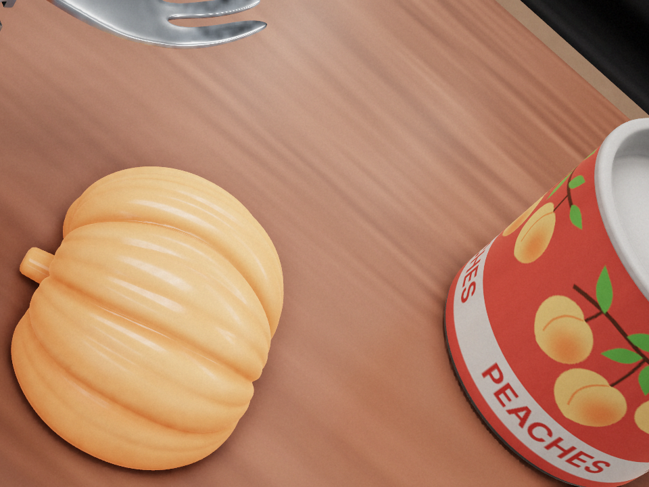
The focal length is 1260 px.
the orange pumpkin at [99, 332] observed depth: 8.3 inches
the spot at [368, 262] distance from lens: 11.3 inches
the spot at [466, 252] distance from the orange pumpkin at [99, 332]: 4.7 inches
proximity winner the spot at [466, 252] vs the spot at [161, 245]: The spot at [161, 245]
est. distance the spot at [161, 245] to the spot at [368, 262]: 3.1 inches
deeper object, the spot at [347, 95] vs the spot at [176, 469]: The spot at [347, 95]
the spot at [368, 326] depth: 10.8 inches
